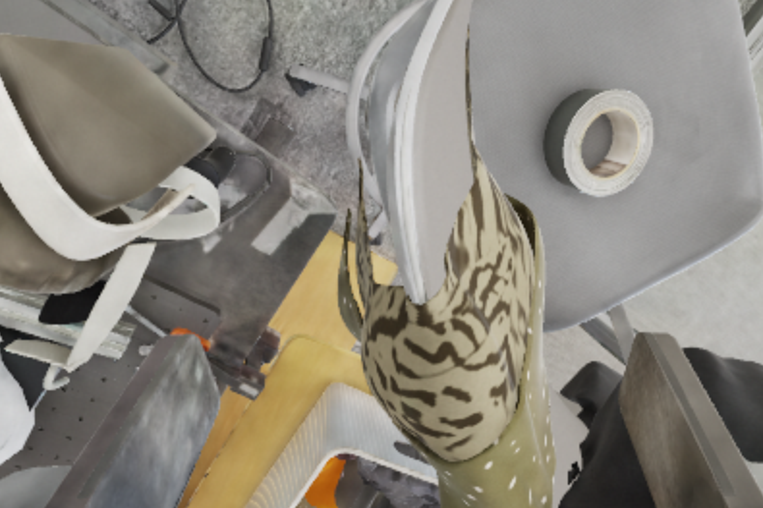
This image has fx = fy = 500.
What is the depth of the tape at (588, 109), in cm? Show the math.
Actual span: about 13.2 cm
Edge pixels: (542, 142), (652, 142)
Span in pixels = 652 - 542 = 110 px
Depth = focal length * actual span / span in pixels = 500 * 13.2 / 110 = 60.0 cm
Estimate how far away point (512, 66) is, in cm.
56.1
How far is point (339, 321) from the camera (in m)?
1.425
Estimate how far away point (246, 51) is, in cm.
115.6
